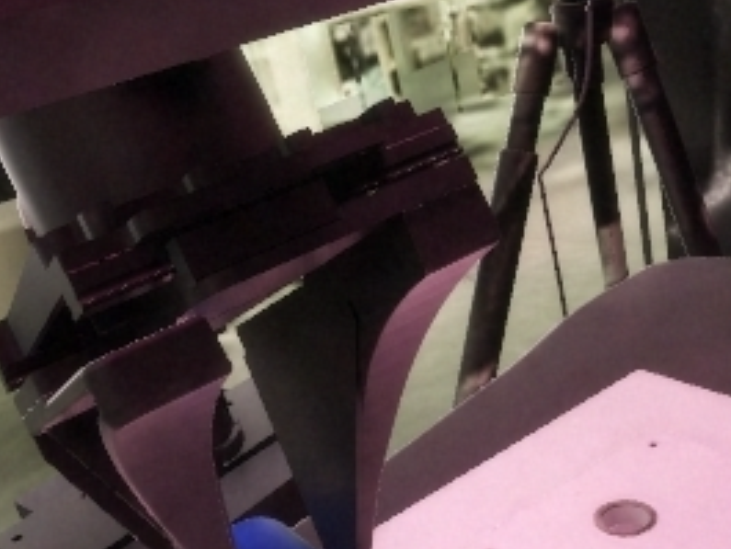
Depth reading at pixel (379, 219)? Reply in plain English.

15.3 centimeters or so.

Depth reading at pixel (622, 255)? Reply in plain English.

75.9 centimeters or so.

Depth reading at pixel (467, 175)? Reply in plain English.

16.4 centimeters or so.

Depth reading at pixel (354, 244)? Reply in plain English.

17.4 centimeters or so.

